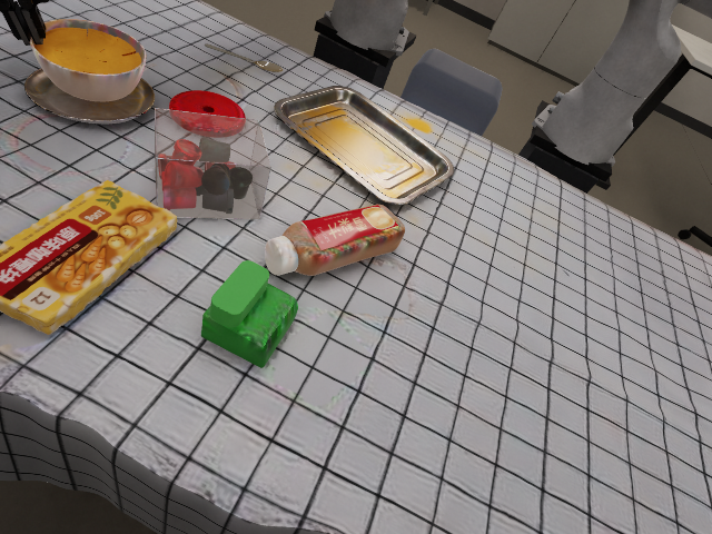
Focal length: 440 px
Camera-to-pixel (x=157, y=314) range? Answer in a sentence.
I'd estimate 398 mm.
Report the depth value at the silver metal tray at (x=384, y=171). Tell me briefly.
Looks like 656 mm.
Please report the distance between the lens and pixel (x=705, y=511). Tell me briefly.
448 mm, roughly.
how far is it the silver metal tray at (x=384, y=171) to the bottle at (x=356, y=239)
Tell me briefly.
About 210 mm, straight-line.
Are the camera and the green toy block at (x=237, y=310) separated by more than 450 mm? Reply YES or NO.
NO
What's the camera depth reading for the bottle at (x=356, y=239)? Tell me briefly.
482 mm.
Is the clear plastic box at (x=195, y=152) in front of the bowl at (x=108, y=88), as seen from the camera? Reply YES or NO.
YES
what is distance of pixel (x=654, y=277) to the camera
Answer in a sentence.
Its depth is about 709 mm.
